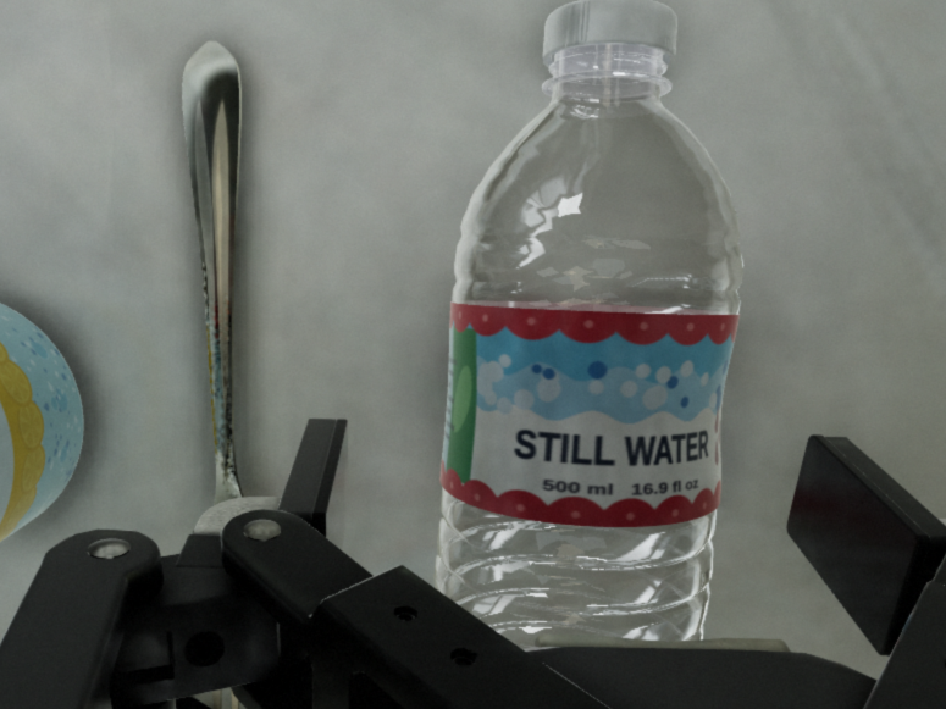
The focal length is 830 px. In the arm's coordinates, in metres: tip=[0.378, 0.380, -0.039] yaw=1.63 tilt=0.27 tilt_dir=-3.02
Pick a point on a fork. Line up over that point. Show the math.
Fork: pixel (222, 114)
Going straight down, the gripper lands at: (523, 411)
Error right in the image: about -0.080 m
Error up in the image: about 0.072 m
Image right, in the arm's axes = (cos(yaw), sin(yaw)) = (cos(1.63), sin(1.63)) = (-0.059, 0.998)
Image up, in the arm's axes = (-sin(yaw), cos(yaw)) = (-0.998, -0.059)
Move = error right * image right + error up * image up = -0.080 * (-0.059, 0.998) + 0.072 * (-0.998, -0.059) = (-0.067, -0.084) m
Target = tip + move = (0.378, 0.380) + (-0.067, -0.084) = (0.311, 0.296) m
Distance to move = sqrt((-0.067)^2 + (-0.084)^2) = 0.107 m
Lined up before the move (within 0.02 m)? 0.107 >= 0.02, so no
